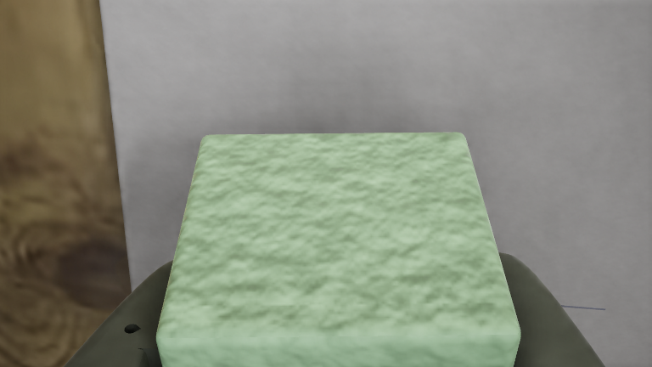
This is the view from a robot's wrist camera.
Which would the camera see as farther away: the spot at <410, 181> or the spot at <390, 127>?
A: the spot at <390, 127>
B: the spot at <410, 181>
A
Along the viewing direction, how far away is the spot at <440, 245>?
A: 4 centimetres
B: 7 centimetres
B
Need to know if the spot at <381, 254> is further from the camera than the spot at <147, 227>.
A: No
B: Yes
A
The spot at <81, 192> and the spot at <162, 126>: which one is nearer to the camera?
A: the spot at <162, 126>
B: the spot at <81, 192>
A
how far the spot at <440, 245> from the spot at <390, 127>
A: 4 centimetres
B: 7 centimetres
B
